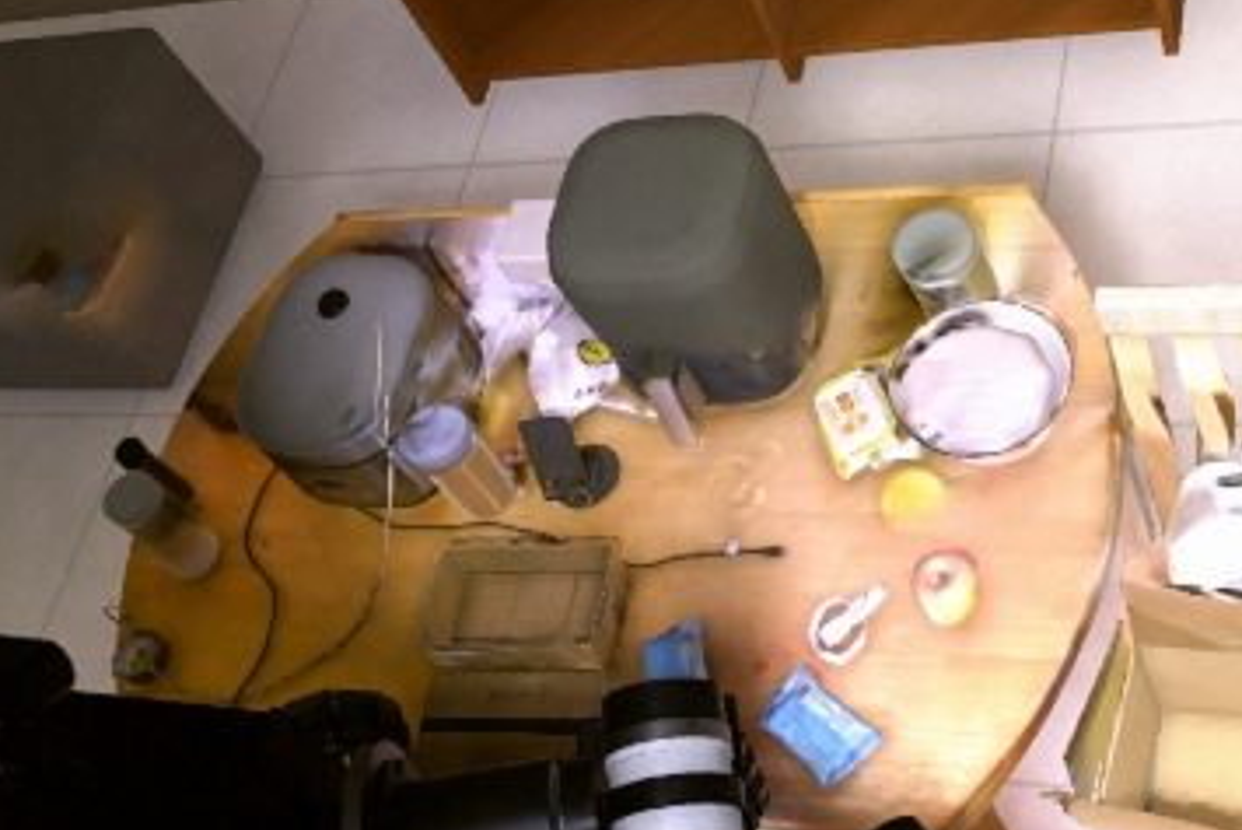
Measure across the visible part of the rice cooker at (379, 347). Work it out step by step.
Real span ~ 32.1 cm
Edge pixels: (308, 497), (418, 266)
Apparent span = sqrt((418 - 308)**2 + (497 - 266)**2) = 256 px
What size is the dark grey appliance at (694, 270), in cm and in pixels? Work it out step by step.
Real span ~ 37.9 cm
Edge pixels: (604, 126), (774, 398)
Apparent span = sqrt((774 - 604)**2 + (398 - 126)**2) = 321 px
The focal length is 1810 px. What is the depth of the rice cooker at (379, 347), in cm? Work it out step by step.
Depth = focal length * real span / apparent span = 1810 * 32.1 / 256 = 227.0 cm
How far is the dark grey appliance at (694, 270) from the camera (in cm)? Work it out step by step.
Depth = focal length * real span / apparent span = 1810 * 37.9 / 321 = 213.7 cm
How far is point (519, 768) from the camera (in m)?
1.345
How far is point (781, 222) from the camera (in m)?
2.089
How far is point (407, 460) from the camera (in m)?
2.130
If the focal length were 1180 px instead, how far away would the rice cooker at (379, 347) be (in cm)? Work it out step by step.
Depth = focal length * real span / apparent span = 1180 * 32.1 / 256 = 148.0 cm
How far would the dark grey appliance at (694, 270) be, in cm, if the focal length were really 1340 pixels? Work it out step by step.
Depth = focal length * real span / apparent span = 1340 * 37.9 / 321 = 158.2 cm
